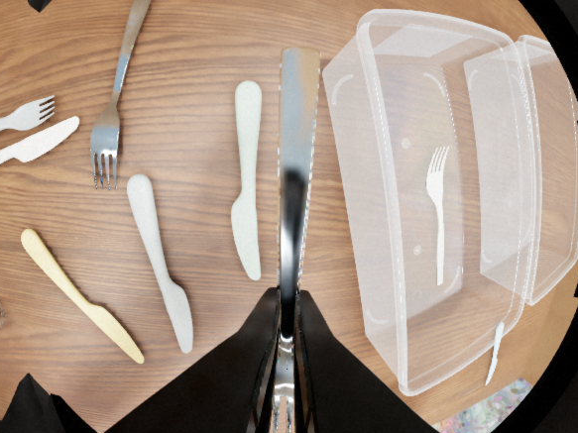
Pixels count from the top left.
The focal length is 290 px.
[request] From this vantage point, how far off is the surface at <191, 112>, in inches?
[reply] 8.6
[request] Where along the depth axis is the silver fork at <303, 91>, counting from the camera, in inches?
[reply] 3.3
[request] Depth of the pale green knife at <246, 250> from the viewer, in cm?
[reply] 24.6
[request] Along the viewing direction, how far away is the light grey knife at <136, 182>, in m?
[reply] 0.208
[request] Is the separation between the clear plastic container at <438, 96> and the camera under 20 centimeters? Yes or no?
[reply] No.
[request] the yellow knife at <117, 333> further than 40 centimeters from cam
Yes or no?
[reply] No.
